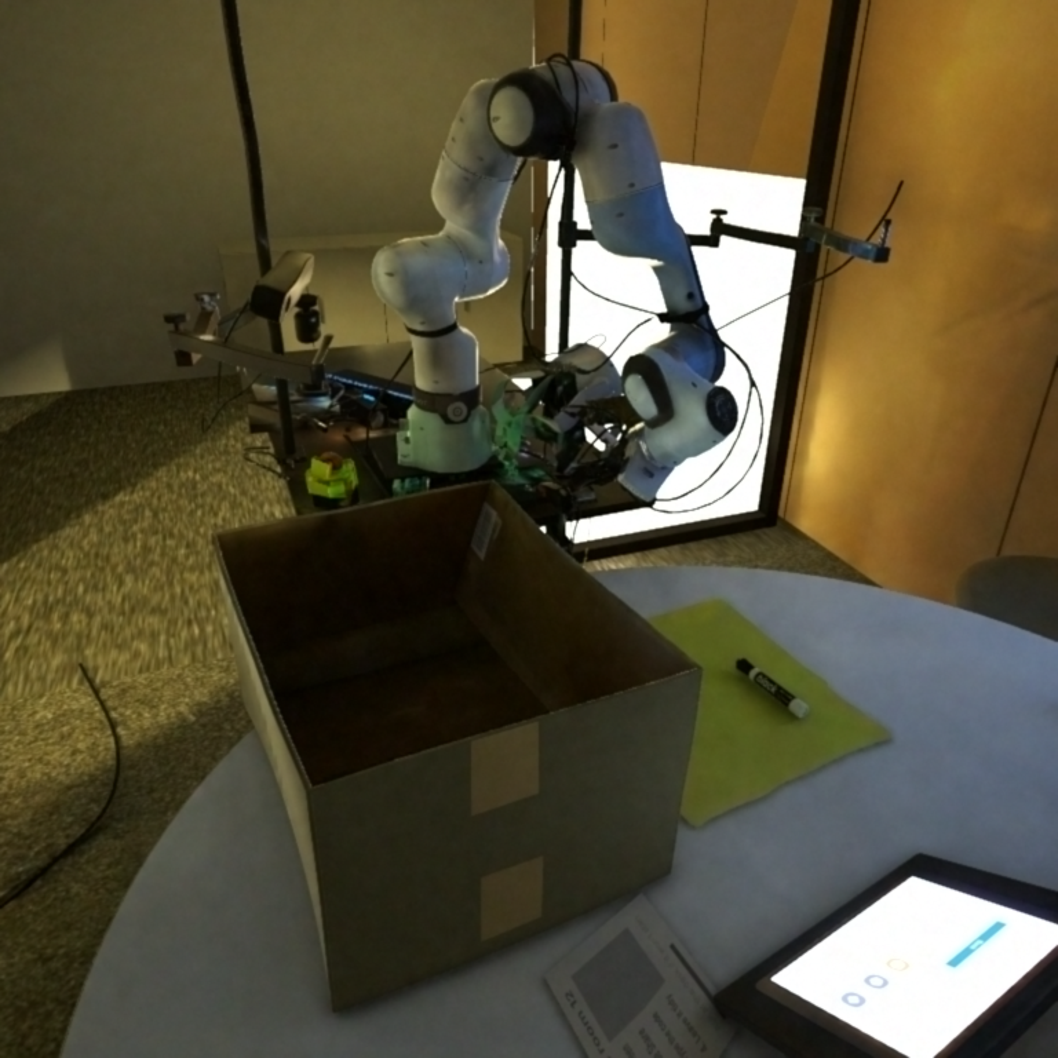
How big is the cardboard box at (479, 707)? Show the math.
Real size: about 53.4 cm
Endpoints: (418, 493), (544, 931)
Size in the image = sqrt((544 - 418)^2 + (931 - 493)^2) = 456 px
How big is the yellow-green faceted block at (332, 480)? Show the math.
Real size: about 9.2 cm
Endpoints: (332, 453), (332, 508)
Size in the image = 508 - 453 = 55 px
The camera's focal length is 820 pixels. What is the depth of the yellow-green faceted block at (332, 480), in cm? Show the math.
Depth = focal length * real size / size in the image = 820 * 9.2 / 55 = 137.2 cm
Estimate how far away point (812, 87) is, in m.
2.646
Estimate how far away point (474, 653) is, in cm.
116.9
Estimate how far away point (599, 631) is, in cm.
85.4
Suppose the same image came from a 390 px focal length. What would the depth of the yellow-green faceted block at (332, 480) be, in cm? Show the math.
Depth = focal length * real size / size in the image = 390 * 9.2 / 55 = 65.2 cm
